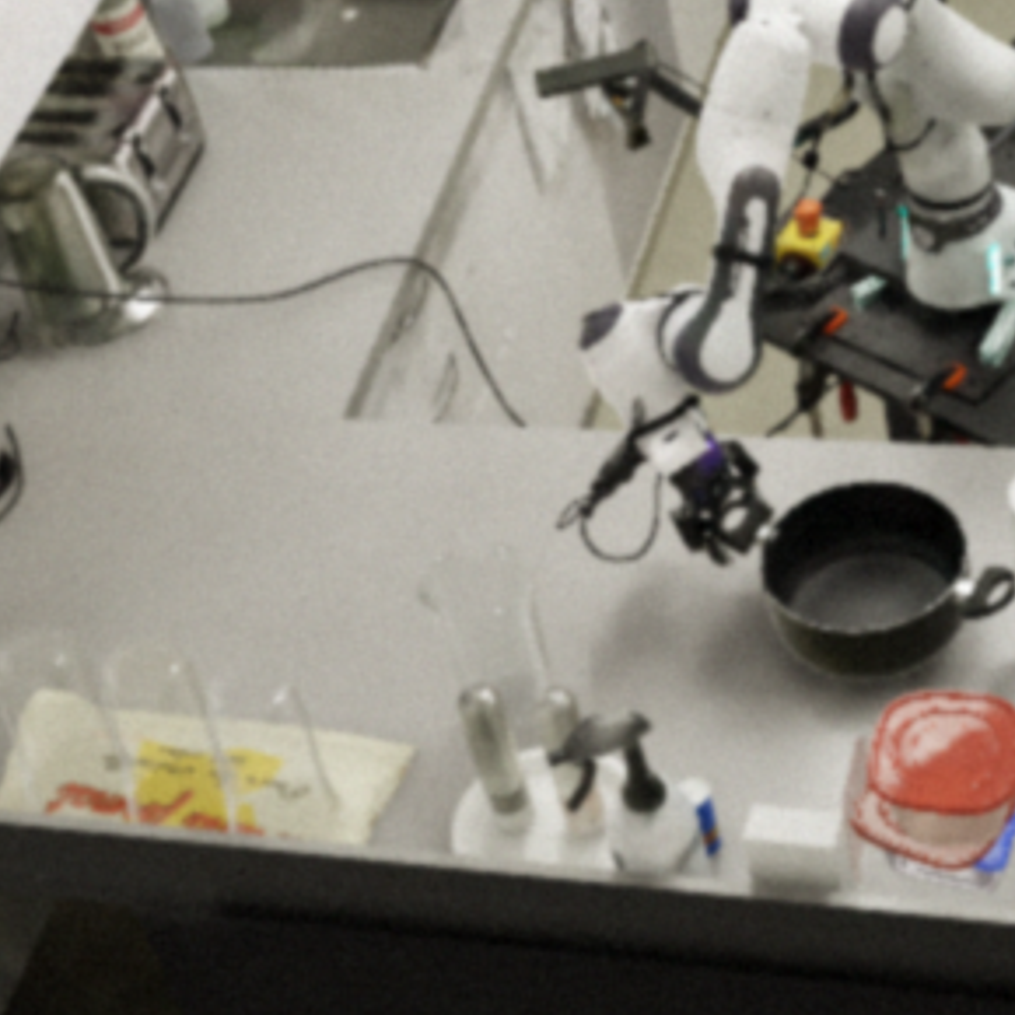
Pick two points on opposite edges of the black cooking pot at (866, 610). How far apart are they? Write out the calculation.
Actual size ≈ 25.6 cm
Edge pixels: (770, 617), (951, 508)
Size in the image = √((951 − 770)² + (617 − 508)²) = 211 px
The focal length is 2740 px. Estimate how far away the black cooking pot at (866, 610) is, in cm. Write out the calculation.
Depth = focal length × actual size ÷ size in the image = 2740 × 25.6 ÷ 211 = 332.4 cm
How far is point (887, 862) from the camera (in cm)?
301.3
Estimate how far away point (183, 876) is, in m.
3.150
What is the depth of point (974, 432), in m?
3.532
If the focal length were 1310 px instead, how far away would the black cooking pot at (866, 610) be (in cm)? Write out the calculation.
Depth = focal length × actual size ÷ size in the image = 1310 × 25.6 ÷ 211 = 158.9 cm
